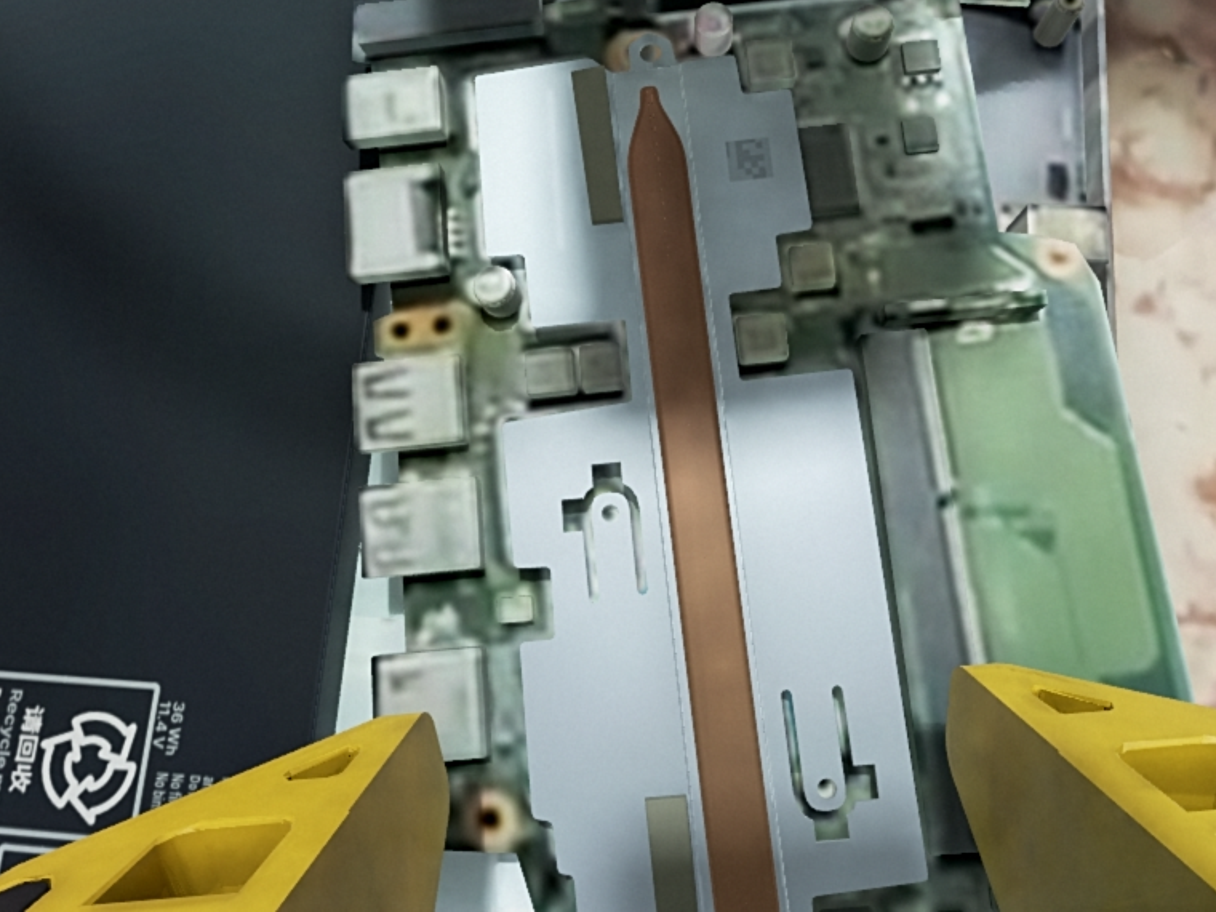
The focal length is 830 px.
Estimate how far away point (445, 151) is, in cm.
12.8
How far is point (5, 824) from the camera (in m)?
0.12
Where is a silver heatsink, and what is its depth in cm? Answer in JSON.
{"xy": [664, 256], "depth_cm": 11.8}
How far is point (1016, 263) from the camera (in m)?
0.12
